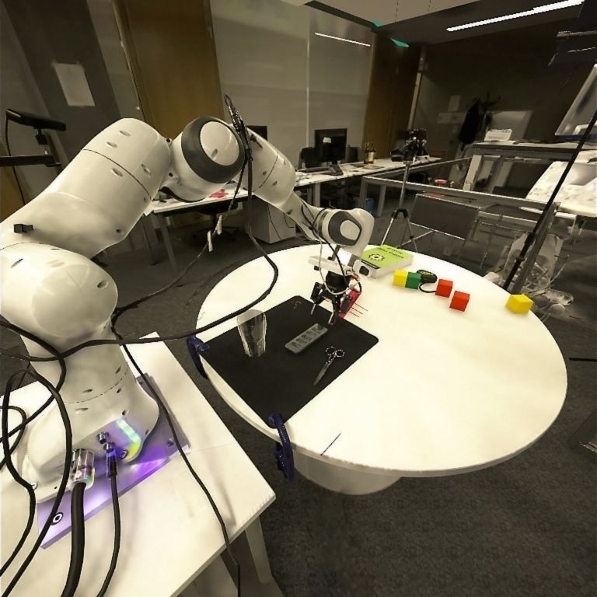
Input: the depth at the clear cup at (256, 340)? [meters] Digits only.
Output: 0.741
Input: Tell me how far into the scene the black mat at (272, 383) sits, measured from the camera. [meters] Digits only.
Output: 0.704
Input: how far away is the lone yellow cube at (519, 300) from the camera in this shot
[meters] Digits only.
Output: 0.942
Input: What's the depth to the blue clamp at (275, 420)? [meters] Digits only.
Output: 0.583
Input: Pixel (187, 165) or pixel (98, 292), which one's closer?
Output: pixel (98, 292)
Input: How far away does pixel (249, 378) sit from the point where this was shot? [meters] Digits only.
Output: 0.717
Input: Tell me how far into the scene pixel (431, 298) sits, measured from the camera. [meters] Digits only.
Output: 1.050
